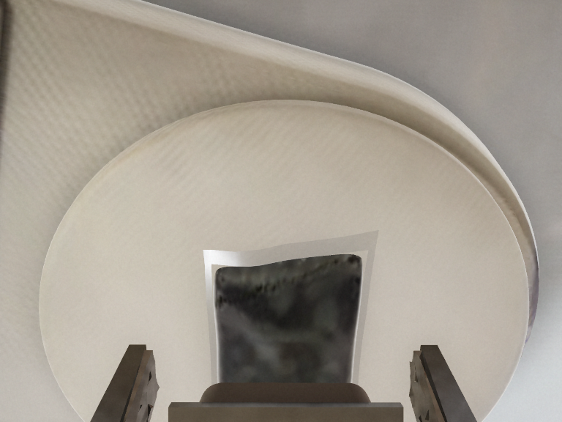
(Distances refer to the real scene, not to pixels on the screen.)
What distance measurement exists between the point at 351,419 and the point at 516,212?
127 millimetres

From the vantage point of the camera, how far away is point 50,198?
0.17 meters

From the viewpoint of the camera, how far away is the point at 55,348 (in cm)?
18.4

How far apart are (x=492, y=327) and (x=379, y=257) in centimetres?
4.2

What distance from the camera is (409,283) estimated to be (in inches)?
6.89

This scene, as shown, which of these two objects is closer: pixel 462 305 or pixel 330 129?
pixel 330 129

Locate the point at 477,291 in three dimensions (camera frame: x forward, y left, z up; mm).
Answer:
(176, -55, -22)

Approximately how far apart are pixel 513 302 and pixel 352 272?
0.05 meters

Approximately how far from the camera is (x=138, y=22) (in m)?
0.15

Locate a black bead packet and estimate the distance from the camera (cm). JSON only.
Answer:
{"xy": [257, 302], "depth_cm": 16.2}

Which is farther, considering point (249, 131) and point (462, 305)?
point (462, 305)

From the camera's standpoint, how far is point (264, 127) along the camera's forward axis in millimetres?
154

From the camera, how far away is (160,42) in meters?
0.16

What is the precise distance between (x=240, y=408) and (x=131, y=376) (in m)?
0.09

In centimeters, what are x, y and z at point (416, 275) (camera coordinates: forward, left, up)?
(17.4, -3.8, -1.8)

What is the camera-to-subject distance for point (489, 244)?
16.9cm

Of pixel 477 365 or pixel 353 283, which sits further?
pixel 477 365

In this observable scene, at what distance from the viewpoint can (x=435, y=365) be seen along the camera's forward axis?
0.16m
